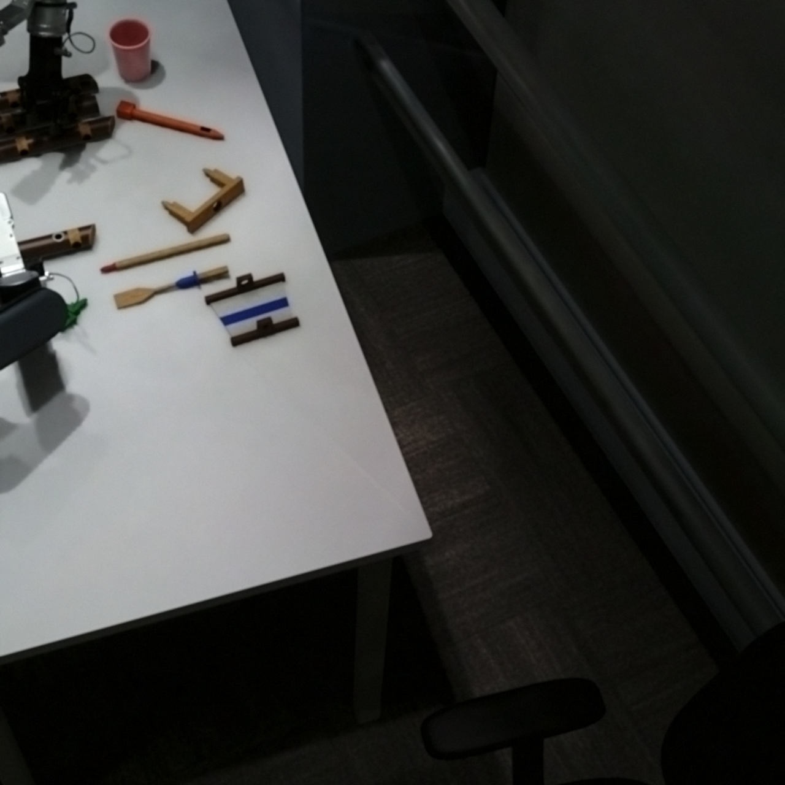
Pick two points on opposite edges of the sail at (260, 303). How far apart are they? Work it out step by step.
Physical size ≈ 10.6 cm
Edge pixels: (218, 317), (286, 295)
Size in the image = √((286 - 218)² + (317 - 295)²) = 71 px
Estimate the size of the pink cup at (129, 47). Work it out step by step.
Physical size ≈ 10.1 cm
Edge pixels: (129, 17), (129, 81)
Size in the image = 81 - 17 = 64 px
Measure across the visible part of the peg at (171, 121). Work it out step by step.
Physical size ≈ 17.9 cm
Edge pixels: (116, 108), (224, 135)
Size in the image = √((224 - 116)² + (135 - 108)²) = 111 px
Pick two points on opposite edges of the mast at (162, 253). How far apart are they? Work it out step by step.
Physical size ≈ 20.0 cm
Edge pixels: (100, 270), (229, 236)
Size in the image = √((229 - 100)² + (270 - 236)²) = 133 px
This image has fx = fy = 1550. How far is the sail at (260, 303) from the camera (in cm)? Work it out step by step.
Distance = focal length × physical size / size in the image = 1550 × 10.6 / 71 = 231.4 cm
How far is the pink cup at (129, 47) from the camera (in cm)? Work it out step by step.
Distance = focal length × physical size / size in the image = 1550 × 10.1 / 64 = 244.6 cm
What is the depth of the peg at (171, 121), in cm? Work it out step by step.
Distance = focal length × physical size / size in the image = 1550 × 17.9 / 111 = 250.0 cm
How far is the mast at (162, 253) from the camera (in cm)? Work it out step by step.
Distance = focal length × physical size / size in the image = 1550 × 20.0 / 133 = 233.1 cm
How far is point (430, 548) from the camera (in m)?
2.920
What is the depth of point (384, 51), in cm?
279.3
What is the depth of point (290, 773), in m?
2.668
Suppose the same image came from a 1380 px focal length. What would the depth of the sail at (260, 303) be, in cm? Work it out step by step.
Distance = focal length × physical size / size in the image = 1380 × 10.6 / 71 = 206.0 cm
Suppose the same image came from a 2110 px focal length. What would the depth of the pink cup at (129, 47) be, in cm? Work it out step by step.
Distance = focal length × physical size / size in the image = 2110 × 10.1 / 64 = 333.0 cm
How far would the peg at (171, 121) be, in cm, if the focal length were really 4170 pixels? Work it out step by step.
Distance = focal length × physical size / size in the image = 4170 × 17.9 / 111 = 672.5 cm
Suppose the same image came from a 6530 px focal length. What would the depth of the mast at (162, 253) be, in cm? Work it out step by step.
Distance = focal length × physical size / size in the image = 6530 × 20.0 / 133 = 982.0 cm
